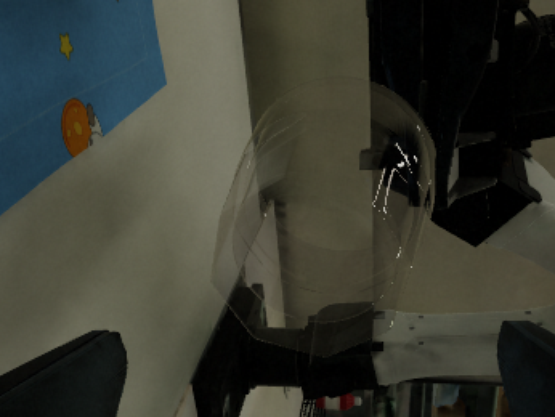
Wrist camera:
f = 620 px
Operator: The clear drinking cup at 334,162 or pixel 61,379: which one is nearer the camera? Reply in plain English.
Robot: The closer one is pixel 61,379.
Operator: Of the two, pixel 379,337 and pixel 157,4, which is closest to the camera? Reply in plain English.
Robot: Closer: pixel 157,4
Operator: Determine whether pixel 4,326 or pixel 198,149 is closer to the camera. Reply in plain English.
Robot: The closer one is pixel 4,326.
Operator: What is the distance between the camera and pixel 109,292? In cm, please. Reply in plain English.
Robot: It's 40.6 cm away.
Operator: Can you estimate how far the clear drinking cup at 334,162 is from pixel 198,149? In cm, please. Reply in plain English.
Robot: I get 40.0 cm.
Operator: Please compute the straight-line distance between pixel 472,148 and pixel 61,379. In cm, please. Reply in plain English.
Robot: About 24.5 cm.
